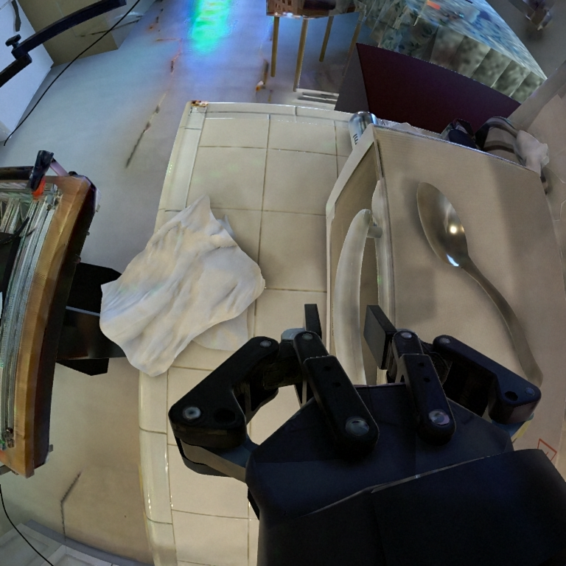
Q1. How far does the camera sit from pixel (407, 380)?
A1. 9 cm

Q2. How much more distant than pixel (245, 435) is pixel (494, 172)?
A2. 14 cm

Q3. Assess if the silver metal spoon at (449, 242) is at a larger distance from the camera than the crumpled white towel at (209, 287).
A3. no

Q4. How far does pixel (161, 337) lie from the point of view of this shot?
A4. 33 cm

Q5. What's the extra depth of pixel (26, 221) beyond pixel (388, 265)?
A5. 15 cm

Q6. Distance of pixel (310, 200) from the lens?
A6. 41 cm

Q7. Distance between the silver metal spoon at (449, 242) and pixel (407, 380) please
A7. 15 cm

